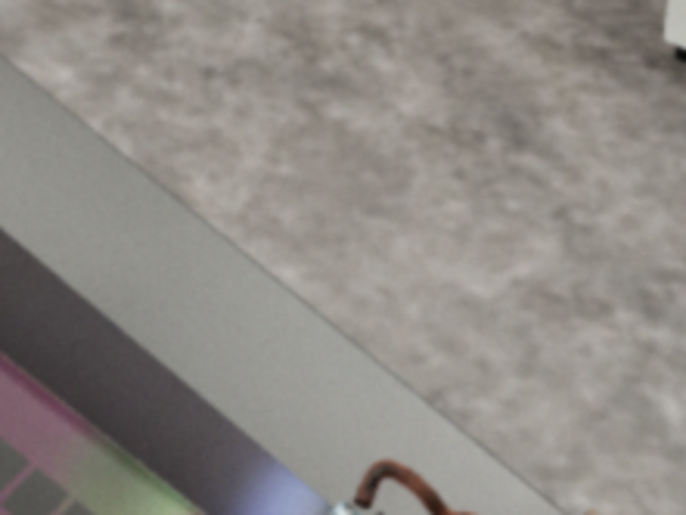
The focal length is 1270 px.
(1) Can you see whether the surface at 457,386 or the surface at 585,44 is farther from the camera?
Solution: surface at 585,44
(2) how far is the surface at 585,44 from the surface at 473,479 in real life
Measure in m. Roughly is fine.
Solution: 1.3
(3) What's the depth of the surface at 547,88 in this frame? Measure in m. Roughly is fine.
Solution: 1.8
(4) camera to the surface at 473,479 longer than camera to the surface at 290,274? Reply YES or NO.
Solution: NO
